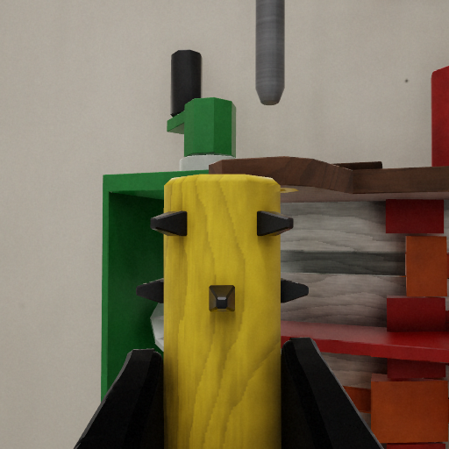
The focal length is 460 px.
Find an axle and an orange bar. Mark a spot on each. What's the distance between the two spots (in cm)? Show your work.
Axle: at (274, 20), depth ≈ 12.2 cm
Orange bar: at (428, 277), depth ≈ 15.3 cm
Difference across the image ≈ 9.0 cm
Depth difference = 15.3 − 12.2 = 3.1 cm
Straight-line distance = √(difference across the image² + depth difference²) = √(9.0² + 3.1²) = 9.5 cm
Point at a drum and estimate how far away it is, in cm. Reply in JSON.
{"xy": [225, 374], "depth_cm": 8.0}
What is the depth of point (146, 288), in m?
0.090
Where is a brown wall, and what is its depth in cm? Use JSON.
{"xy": [307, 177], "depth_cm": 11.3}
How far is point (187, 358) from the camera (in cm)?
8.2
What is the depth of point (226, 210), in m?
0.081
